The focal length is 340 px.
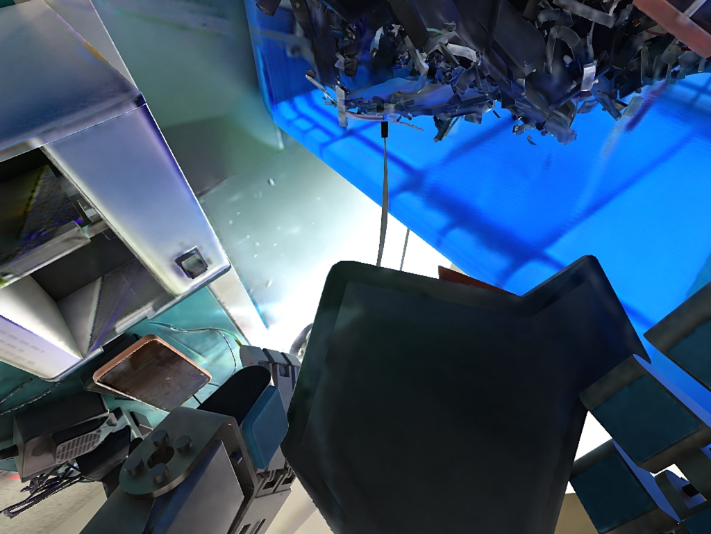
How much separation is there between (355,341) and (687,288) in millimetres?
244

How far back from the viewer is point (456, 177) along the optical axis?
29.2 cm

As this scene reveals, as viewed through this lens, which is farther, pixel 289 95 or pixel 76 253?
pixel 289 95

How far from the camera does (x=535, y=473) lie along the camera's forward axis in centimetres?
13.8

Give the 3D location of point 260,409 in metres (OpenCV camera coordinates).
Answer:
(-0.030, 0.045, 0.108)

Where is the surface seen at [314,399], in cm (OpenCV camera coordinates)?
(-1.5, 4.9, 12.9)

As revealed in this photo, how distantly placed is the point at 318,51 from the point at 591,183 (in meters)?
0.276

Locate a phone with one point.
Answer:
(128, 372)

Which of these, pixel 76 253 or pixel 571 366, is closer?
pixel 571 366

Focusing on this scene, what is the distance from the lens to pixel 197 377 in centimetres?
50.7

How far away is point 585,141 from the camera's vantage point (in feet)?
1.055

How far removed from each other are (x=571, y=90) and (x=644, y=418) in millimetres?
265

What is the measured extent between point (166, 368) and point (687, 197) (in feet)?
1.882

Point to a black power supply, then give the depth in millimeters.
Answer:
(55, 434), 377 millimeters

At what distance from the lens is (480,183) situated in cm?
28.8

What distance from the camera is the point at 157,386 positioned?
45.7 centimetres

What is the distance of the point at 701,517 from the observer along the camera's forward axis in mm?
95

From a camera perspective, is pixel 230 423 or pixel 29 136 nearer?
pixel 230 423

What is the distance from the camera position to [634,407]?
11.4 cm
